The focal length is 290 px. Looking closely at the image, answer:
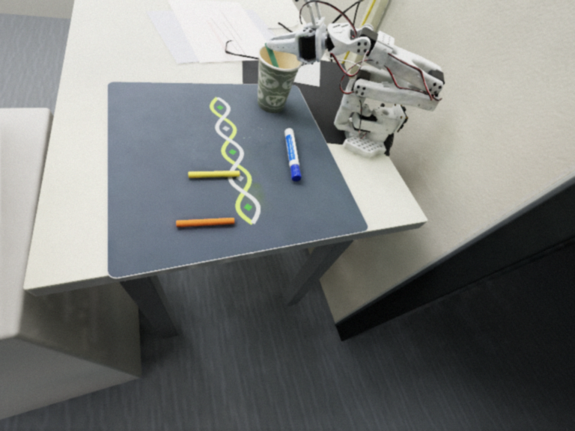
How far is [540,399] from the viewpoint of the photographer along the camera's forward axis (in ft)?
3.787

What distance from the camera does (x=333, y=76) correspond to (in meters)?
0.714

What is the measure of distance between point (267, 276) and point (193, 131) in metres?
0.786

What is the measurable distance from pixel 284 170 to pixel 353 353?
87.9 cm

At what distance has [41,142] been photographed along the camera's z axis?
0.461 metres

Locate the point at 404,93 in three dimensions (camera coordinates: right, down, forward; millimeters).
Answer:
(195, -203, 476)

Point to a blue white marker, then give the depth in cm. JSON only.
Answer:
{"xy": [290, 139], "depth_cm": 52.9}

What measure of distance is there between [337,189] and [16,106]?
1682 millimetres

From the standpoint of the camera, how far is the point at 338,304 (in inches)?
42.92

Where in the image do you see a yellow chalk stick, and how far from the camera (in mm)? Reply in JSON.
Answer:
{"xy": [233, 173], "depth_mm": 467}

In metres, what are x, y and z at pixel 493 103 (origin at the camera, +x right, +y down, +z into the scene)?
(0.341, -0.185, 0.471)

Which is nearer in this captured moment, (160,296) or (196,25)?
(160,296)

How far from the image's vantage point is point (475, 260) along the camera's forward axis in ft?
1.763

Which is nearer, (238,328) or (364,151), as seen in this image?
(364,151)

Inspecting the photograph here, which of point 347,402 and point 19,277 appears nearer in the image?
point 19,277

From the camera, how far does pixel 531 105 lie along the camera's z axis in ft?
1.385

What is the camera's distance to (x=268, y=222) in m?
0.442

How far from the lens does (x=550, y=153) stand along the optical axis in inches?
16.11

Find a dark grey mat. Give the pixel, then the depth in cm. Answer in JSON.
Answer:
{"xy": [284, 216], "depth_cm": 45.4}

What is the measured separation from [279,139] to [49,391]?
0.772 m

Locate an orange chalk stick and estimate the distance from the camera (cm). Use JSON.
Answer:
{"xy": [224, 220], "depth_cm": 41.6}

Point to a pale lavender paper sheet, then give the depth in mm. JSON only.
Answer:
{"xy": [163, 26], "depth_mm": 666}
